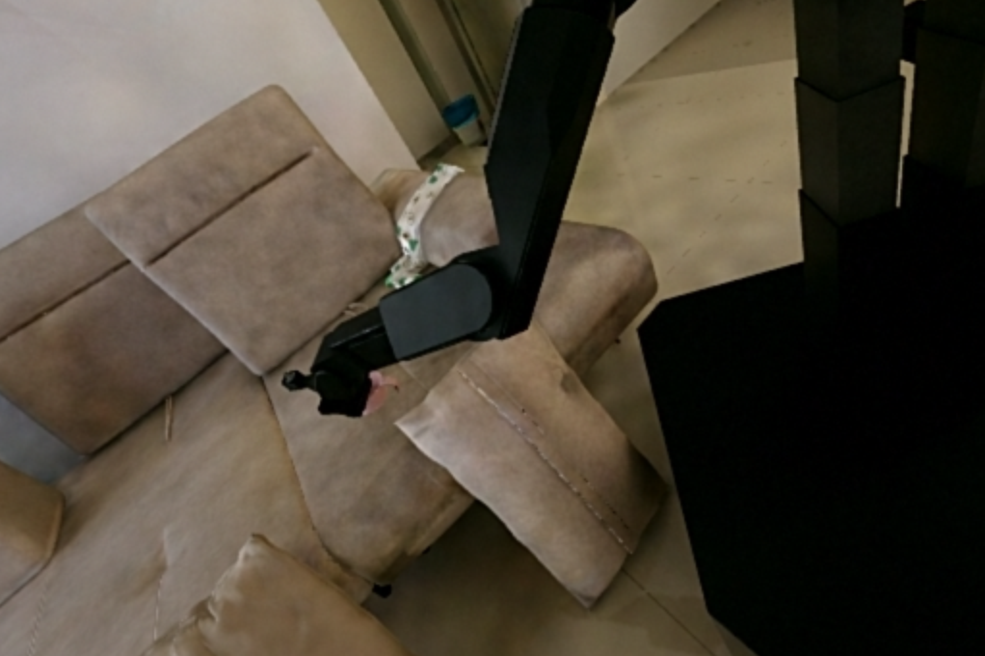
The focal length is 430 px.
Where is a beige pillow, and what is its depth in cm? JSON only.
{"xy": [606, 487], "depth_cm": 75.0}
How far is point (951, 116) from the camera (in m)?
0.369
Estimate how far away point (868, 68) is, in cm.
33.3
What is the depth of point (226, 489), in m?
0.936
